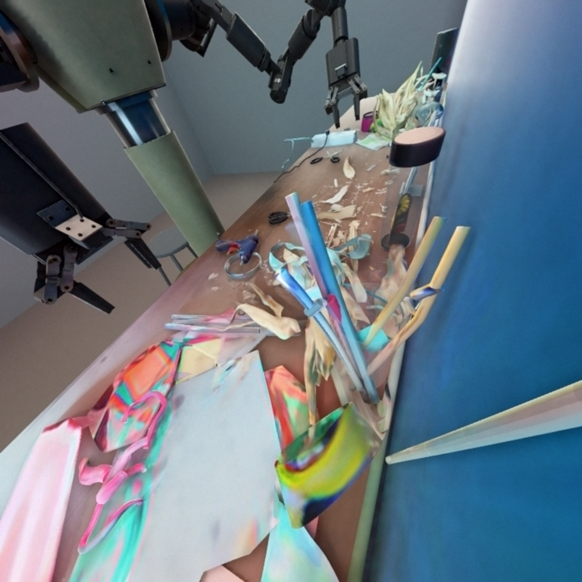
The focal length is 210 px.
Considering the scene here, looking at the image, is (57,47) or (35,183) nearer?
(35,183)

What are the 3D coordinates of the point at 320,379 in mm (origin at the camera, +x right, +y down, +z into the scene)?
(36, 108, 259)

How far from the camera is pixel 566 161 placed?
6.7cm

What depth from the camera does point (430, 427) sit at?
0.429ft

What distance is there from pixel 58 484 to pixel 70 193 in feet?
1.15

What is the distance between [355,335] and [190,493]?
0.842ft

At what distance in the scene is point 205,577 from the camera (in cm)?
19.8

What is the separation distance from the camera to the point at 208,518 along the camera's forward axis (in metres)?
0.22

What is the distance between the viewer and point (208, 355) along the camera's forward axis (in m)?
0.35

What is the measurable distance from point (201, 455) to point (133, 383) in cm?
17.6

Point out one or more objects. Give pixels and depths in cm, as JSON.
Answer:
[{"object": "blue glue gun", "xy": [244, 250], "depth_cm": 47.7}, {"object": "yellow-green tape roll", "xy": [326, 443], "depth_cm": 18.7}, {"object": "pale pink paper", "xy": [24, 553], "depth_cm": 23.2}, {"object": "long thin pale rod", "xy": [548, 416], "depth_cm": 4.3}]

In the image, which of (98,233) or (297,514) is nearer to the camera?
(297,514)

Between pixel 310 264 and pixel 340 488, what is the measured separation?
0.17 meters

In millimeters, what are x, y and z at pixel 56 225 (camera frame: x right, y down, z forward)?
(-256, -71, 232)

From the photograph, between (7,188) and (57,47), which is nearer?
(7,188)

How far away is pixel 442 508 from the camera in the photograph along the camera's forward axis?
9.2 centimetres

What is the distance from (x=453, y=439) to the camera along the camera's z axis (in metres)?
0.08

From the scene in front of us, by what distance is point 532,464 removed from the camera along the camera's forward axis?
52mm
